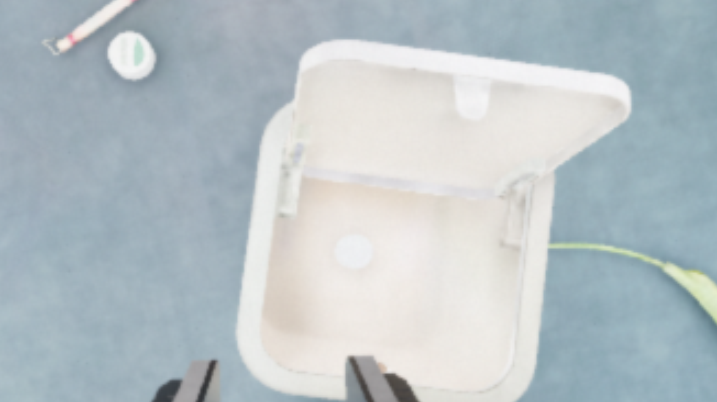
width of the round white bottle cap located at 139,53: 32 millimeters
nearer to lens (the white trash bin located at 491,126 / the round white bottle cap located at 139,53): the white trash bin
